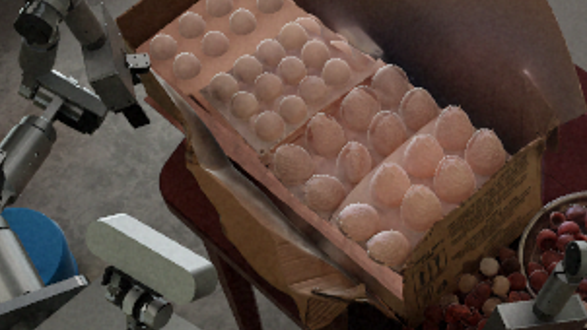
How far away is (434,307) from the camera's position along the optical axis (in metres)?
1.976

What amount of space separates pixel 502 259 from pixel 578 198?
6.99 inches

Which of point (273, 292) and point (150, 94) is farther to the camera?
point (150, 94)

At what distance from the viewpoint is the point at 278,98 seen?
6.949 ft

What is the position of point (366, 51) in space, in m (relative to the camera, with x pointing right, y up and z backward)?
(0.136, 0.212, -2.273)

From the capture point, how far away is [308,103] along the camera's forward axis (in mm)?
2100

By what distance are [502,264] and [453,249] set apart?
0.130 metres

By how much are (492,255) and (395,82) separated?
0.339 metres

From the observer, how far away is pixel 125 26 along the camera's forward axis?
2239 mm

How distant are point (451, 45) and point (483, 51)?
63 millimetres

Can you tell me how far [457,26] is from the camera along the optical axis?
205.9cm

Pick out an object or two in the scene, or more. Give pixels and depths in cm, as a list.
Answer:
- pale pink bumpy tray [317,76]: 213.1 cm
- brown cardboard box [525,94]: 195.1 cm

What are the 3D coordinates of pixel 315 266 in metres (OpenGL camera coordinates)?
(0.035, -0.161, -1.925)

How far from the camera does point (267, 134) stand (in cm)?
205.1

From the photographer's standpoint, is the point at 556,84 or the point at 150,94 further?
the point at 150,94

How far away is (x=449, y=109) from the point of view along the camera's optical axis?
1.954 m

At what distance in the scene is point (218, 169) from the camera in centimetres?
207.1
